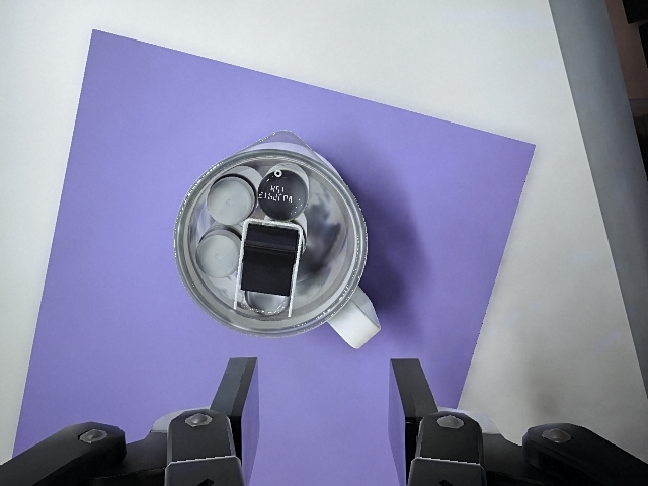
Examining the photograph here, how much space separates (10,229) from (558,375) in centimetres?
34.4

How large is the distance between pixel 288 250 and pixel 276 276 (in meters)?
0.016

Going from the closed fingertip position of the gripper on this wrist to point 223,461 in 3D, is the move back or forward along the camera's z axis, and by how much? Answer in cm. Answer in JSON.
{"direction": "back", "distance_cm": 7.0}

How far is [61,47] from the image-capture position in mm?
385

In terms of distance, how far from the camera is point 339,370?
0.421m

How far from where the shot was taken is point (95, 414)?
421mm

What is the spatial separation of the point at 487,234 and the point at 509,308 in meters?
0.049

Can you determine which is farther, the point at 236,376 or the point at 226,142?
the point at 226,142

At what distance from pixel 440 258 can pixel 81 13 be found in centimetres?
24.9

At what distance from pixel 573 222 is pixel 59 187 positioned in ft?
1.002

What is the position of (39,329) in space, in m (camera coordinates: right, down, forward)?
(-0.171, 0.052, 0.411)

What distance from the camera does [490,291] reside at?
16.30 inches

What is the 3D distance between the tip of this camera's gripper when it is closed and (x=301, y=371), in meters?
0.246

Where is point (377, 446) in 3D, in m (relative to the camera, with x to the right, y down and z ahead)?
(0.033, 0.128, 0.430)

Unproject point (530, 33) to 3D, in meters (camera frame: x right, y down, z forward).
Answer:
(0.118, -0.120, 0.391)

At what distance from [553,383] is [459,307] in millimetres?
80

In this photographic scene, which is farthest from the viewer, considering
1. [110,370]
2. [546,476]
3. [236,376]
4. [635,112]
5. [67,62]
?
[635,112]

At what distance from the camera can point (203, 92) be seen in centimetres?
38.9

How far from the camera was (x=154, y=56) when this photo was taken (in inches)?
15.16

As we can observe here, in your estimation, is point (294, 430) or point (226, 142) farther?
point (294, 430)

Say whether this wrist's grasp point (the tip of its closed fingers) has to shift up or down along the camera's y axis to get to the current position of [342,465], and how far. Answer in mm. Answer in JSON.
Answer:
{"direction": "down", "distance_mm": 101}

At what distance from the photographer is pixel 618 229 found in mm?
413

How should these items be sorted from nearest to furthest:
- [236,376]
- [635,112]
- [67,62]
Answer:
[236,376] → [67,62] → [635,112]

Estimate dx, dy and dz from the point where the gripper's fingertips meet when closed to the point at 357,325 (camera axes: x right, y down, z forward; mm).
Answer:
(16, 0, 149)

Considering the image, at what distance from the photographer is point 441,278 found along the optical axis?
412 mm

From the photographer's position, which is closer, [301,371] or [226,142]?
[226,142]

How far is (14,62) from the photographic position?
38.6 centimetres
